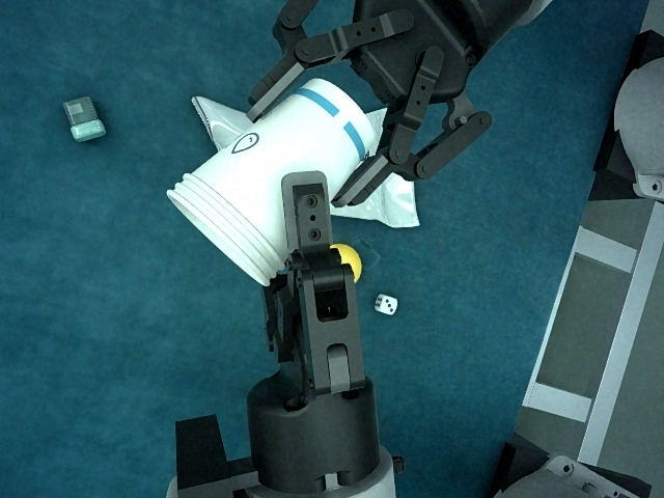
pixel (523, 220) further than 1000 millimeters from cam
Write 1 for yes and 0 for no. -> 0
Can you see whether the white cup at pixel (299, 135) or the small translucent box at pixel (86, 118) is farther from the camera? -> The small translucent box is the more distant one.
camera distance: pixel (590, 400) less than pixel (643, 467)? Write 1 for yes and 0 for no. -> 1
Give me the range from the camera to pixel (67, 339). -> Estimated at 496 millimeters.
Find the real distance, not the image one, between the white cup at pixel (299, 135) and the small translucent box at pixel (86, 118). -> I'd say 274 millimeters.
